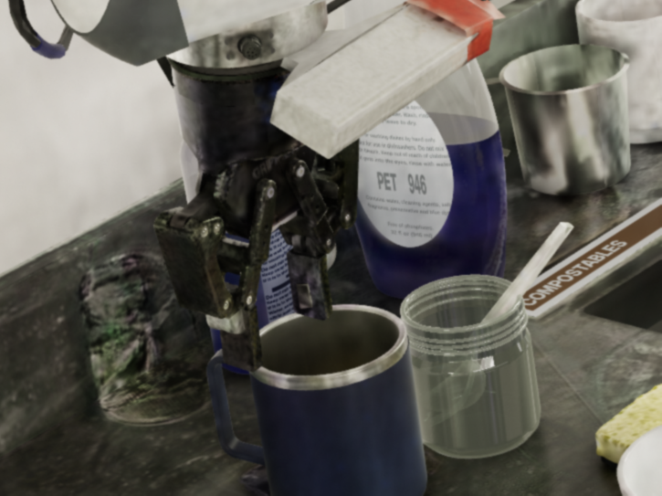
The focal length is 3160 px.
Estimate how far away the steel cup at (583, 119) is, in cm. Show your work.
True span ≈ 7.8 cm
Endpoints: (511, 120), (629, 119)
Span in the image = √((629 - 511)² + (120 - 119)²) = 118 px
Distance from the camera = focal length × true span / span in the image = 3160 × 7.8 / 118 = 208.9 cm
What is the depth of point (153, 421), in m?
1.901
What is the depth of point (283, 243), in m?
1.908
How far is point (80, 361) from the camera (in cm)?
192.3
